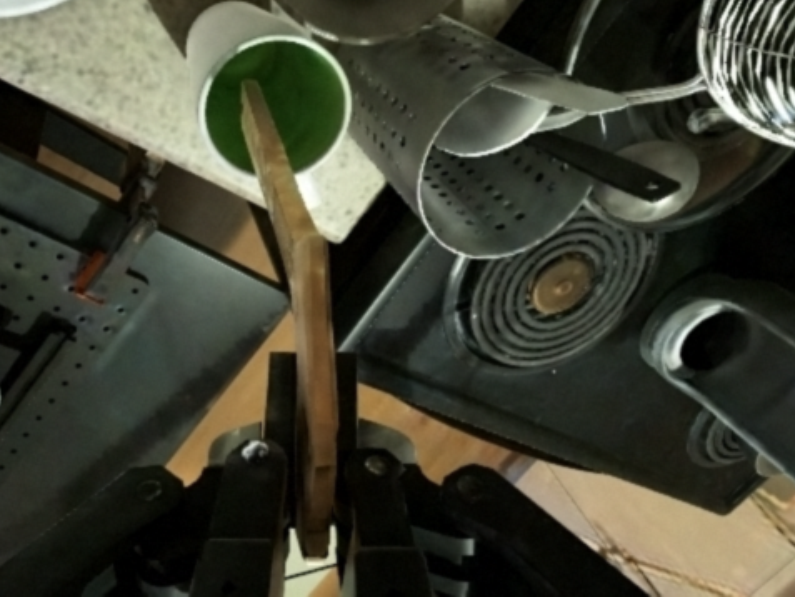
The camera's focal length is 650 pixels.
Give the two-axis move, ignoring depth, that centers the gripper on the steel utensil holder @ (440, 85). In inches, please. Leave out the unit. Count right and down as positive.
[+2.8, -1.3]
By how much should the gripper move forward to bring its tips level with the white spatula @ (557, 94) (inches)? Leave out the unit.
7.4
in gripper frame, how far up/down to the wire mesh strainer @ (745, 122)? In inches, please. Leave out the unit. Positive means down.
-1.0
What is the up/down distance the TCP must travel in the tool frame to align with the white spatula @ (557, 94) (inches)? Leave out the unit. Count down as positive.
-1.5
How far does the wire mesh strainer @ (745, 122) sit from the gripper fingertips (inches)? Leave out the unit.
11.0
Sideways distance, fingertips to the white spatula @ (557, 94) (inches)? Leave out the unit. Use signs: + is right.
+4.8
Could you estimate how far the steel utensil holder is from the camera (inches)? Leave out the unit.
14.5
